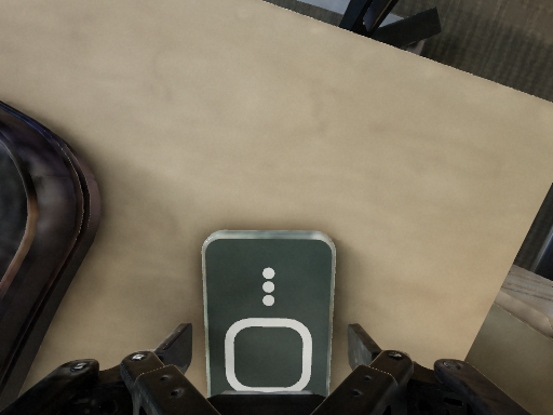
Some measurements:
How far does the surface at (368, 357) sit from the surface at (106, 239)?
roughly 151 millimeters

Let me know the depth of the surface at (132, 152).
roughly 140 millimeters

Tell me the distance from the camera to the surface at (513, 106).
roughly 136 millimeters

